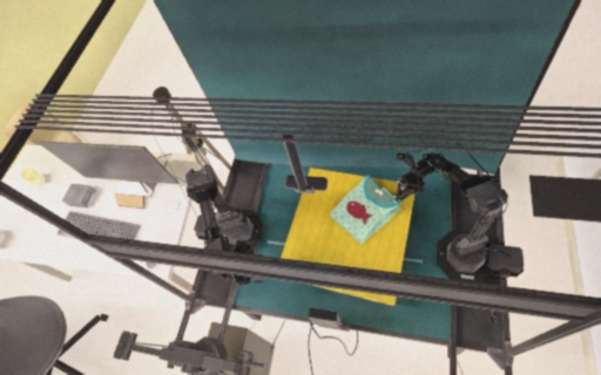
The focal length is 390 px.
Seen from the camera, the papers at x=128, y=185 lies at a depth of 6.6 feet.
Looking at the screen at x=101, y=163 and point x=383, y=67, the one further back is the screen at x=101, y=163.
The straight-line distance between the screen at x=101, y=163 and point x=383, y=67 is 4.4 feet.
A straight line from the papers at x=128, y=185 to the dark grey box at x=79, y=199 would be 0.8 feet long.
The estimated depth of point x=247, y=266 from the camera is 3.1 feet.
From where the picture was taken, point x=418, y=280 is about 2.6 feet away.
